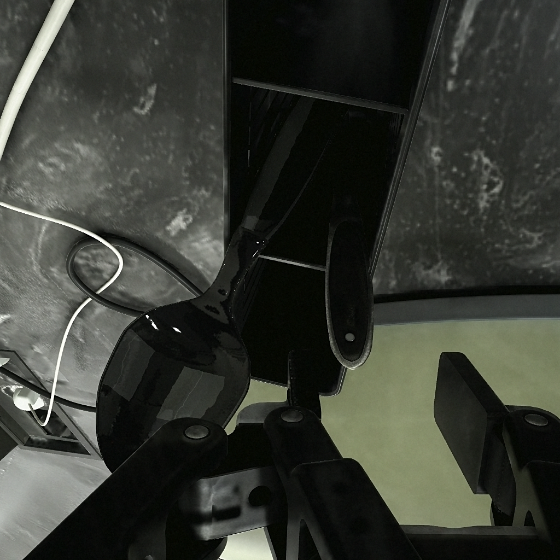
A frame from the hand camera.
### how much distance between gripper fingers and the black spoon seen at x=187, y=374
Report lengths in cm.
approximately 10.6 cm

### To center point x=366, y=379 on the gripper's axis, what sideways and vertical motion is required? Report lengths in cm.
2.7 cm to the right, 8.2 cm down

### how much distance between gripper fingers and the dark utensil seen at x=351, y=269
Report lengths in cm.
approximately 6.3 cm

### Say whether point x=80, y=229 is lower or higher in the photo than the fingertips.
higher

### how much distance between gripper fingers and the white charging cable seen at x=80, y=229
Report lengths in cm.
approximately 28.9 cm

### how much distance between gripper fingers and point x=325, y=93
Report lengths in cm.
approximately 8.7 cm

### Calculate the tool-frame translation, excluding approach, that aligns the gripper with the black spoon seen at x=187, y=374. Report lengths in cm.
6.6 cm to the left, 3.4 cm down

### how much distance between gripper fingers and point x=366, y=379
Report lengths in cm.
approximately 18.9 cm

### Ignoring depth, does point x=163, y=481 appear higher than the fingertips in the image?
no

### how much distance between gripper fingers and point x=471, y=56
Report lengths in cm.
approximately 17.5 cm

